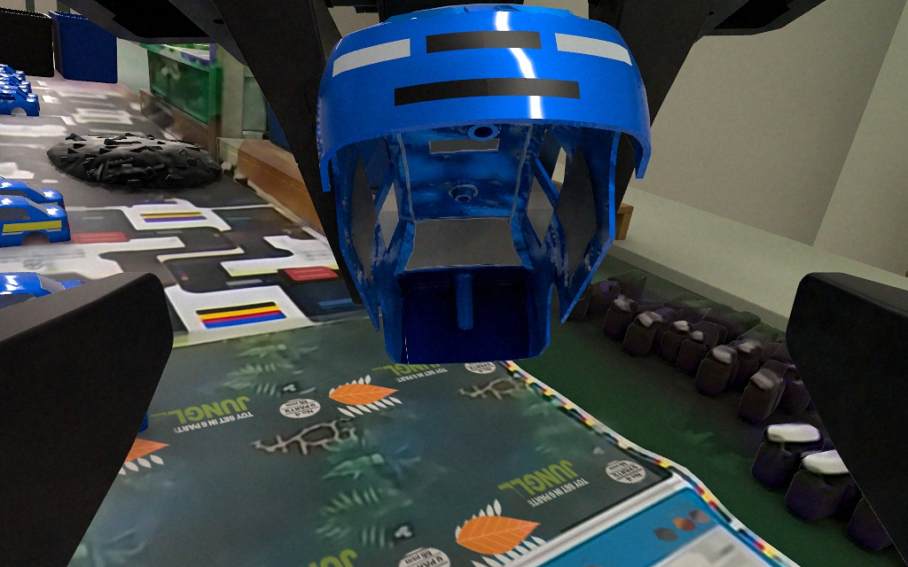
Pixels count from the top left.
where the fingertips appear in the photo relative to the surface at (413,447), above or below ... above
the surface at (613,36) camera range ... 0.079 m
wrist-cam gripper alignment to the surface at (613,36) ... right by 0.017 m / up by 0.032 m
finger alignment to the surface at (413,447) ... left by 0.027 m / down by 0.207 m
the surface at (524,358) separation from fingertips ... 0.115 m
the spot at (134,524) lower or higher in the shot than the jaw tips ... lower
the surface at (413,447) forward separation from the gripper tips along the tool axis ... 0.213 m
